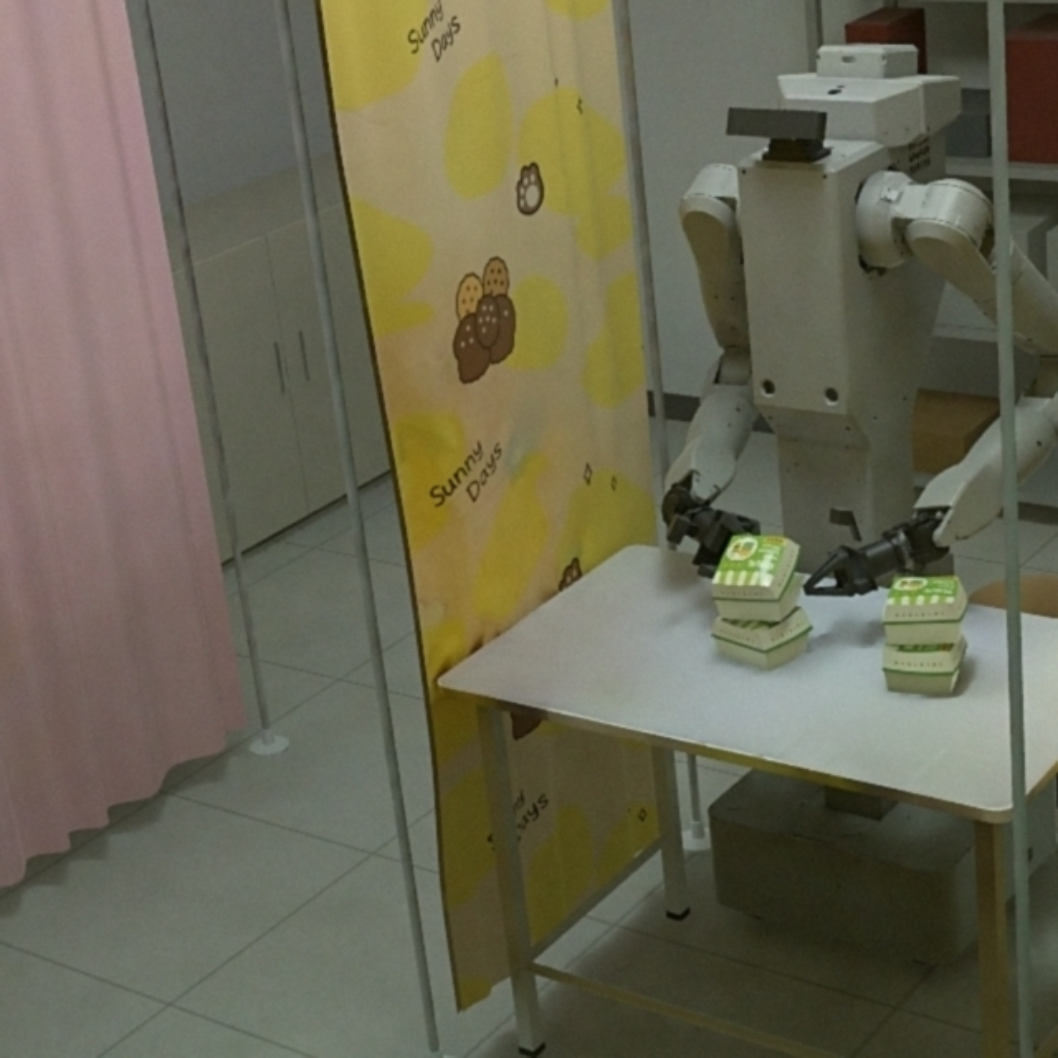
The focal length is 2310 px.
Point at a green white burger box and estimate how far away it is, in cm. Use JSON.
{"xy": [906, 665], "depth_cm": 353.0}
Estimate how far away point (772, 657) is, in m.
3.67
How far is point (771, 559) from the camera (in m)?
3.65
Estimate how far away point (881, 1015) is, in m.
4.04
